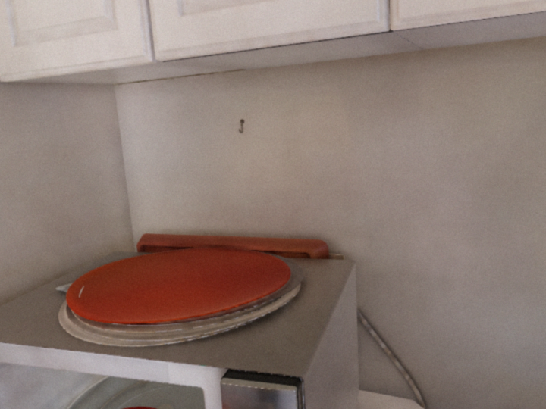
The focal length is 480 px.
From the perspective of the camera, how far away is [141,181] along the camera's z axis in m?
1.169

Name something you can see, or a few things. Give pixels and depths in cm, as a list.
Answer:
- greyish round disc (209,323): 65.9 cm
- red round mat (105,295): 78.9 cm

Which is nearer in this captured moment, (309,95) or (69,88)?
(309,95)

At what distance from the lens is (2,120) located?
882mm

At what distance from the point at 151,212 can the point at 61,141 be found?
270mm

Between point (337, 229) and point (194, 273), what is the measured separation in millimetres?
308

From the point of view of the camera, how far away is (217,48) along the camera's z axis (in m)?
0.670

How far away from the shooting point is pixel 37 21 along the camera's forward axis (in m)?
0.785

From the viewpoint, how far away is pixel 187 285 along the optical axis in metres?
0.817

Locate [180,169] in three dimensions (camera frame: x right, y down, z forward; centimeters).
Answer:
(-21.3, -8.1, 111.6)

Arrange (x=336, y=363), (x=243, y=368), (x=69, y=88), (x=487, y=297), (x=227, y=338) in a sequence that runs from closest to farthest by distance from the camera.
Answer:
(x=243, y=368) < (x=227, y=338) < (x=336, y=363) < (x=487, y=297) < (x=69, y=88)

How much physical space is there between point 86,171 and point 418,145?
0.705 m

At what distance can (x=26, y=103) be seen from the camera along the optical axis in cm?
92.6

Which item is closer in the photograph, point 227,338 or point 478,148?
point 227,338

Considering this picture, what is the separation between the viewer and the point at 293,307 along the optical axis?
72.7cm

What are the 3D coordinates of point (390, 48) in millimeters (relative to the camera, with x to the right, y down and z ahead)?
(187, -250, 778)

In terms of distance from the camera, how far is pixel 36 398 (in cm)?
85.1

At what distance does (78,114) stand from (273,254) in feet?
1.717
